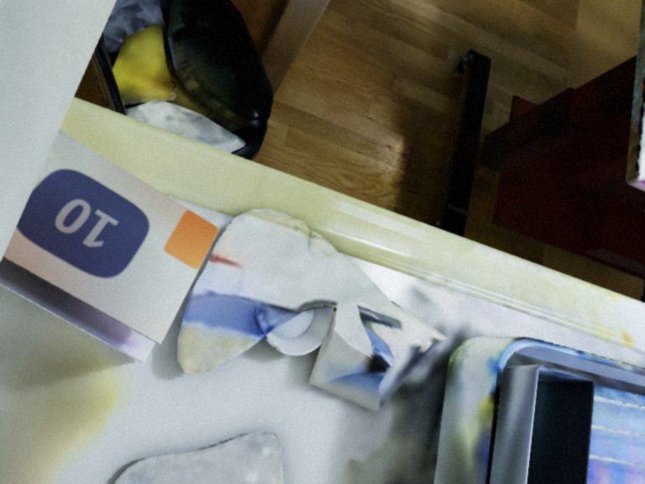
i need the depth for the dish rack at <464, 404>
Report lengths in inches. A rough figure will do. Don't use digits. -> Sixteen inches.
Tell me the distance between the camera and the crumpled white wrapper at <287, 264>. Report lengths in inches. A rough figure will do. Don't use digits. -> Eighteen inches.
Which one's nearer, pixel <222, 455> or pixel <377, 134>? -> Pixel <222, 455>.
